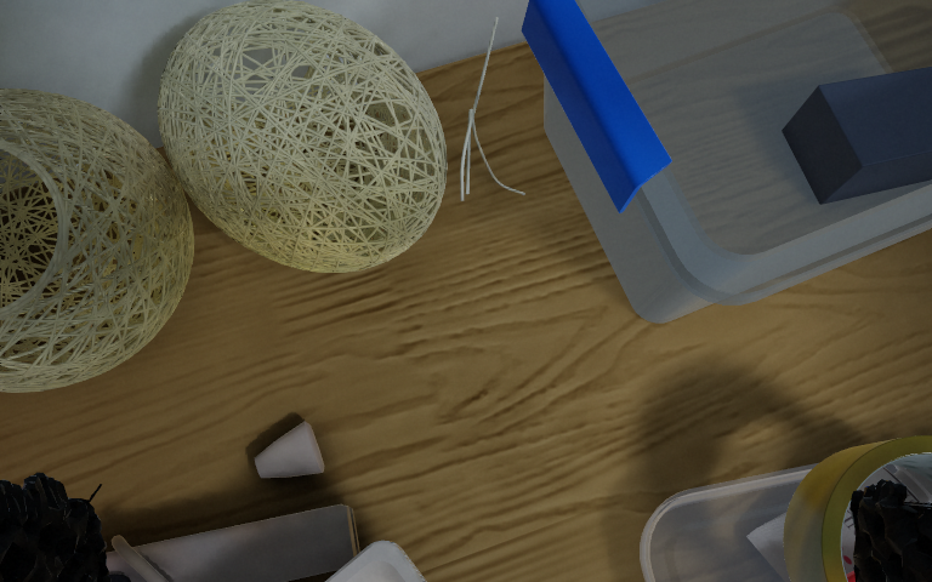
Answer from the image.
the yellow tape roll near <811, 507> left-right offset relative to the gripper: right 13.6 centimetres
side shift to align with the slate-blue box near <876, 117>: right 20.4 centimetres
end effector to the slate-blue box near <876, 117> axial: 31.1 centimetres
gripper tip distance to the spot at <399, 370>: 30.5 centimetres
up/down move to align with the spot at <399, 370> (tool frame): down 5.6 centimetres
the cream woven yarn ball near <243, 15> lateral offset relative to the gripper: left 9.0 centimetres
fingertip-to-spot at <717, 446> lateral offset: right 12.4 centimetres
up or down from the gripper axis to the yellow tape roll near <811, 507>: down
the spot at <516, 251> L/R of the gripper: right
